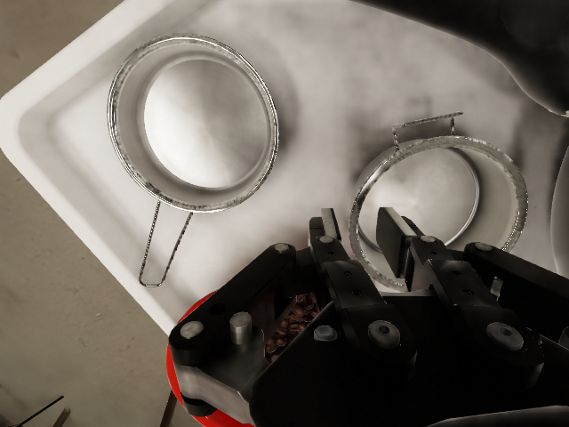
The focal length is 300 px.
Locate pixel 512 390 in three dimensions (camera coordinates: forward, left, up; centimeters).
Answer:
(6.0, -4.7, -3.6)

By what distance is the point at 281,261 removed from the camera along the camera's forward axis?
10.9 centimetres

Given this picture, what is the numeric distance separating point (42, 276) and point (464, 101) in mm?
1475

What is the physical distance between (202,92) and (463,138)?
5.94 inches

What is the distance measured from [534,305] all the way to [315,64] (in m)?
0.16

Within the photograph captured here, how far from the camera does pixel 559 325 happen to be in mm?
88

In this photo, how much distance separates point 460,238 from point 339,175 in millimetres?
98

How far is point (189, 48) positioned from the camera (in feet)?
0.54

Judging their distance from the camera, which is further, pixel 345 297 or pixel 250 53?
pixel 250 53

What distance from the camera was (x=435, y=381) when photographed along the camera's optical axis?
0.06 metres

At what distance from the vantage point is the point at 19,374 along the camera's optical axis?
138.0cm

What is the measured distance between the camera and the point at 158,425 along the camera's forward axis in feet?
4.83

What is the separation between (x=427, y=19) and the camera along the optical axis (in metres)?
0.10

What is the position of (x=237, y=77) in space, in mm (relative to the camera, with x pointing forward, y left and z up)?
(179, 28, 82)

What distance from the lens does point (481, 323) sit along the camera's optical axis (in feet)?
0.22

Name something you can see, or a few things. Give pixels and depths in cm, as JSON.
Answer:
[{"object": "small silver saucepan", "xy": [176, 100], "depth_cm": 18.6}]

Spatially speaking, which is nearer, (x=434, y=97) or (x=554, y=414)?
(x=554, y=414)

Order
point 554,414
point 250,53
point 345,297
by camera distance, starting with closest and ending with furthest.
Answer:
point 554,414 < point 345,297 < point 250,53
